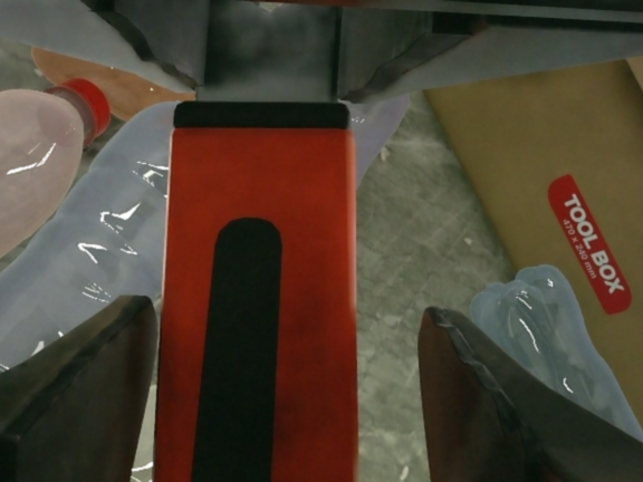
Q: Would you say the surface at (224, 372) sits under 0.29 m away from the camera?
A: yes
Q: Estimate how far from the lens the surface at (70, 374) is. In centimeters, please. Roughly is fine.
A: 11 cm
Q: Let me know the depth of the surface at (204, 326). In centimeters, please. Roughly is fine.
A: 13 cm
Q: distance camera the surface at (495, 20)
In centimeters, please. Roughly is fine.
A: 7 cm
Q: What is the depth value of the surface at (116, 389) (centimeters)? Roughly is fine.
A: 13 cm
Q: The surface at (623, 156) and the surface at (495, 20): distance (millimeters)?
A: 409 mm
